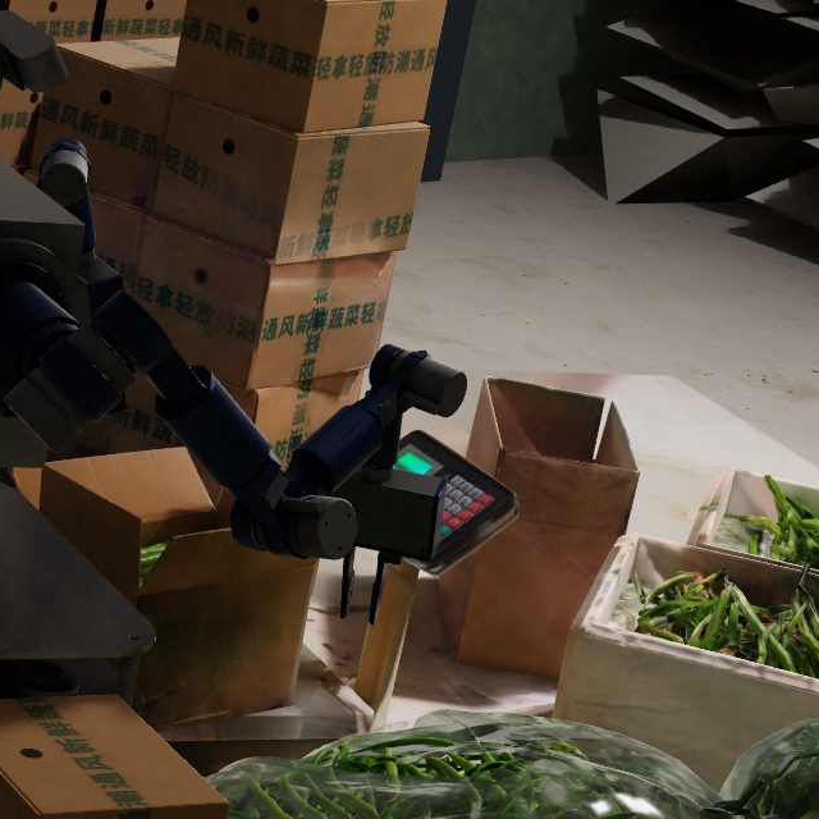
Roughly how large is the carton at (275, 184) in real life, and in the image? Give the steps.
True size ≈ 36.1 cm
Edges: (160, 170), (415, 202)
Apparent size = sqrt((415 - 160)^2 + (202 - 170)^2) = 257 px
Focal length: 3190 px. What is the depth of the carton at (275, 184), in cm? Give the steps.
Distance = focal length * true size / apparent size = 3190 * 36.1 / 257 = 448.1 cm
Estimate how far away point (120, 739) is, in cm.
299.0
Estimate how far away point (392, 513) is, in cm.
352.0
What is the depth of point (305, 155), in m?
4.204
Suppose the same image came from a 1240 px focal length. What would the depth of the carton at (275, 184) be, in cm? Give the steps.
Distance = focal length * true size / apparent size = 1240 * 36.1 / 257 = 174.2 cm
